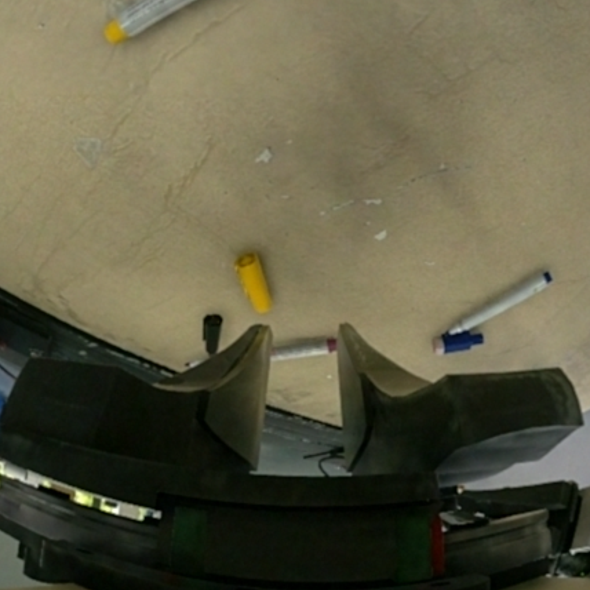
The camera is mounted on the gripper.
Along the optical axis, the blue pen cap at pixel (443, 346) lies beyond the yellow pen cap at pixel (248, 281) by 0.048 m.
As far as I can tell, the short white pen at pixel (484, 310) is 0.201 m from the camera.
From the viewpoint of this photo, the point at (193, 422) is 0.064 m away.
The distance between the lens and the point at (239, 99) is 0.114 m.
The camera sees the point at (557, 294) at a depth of 0.193 m.
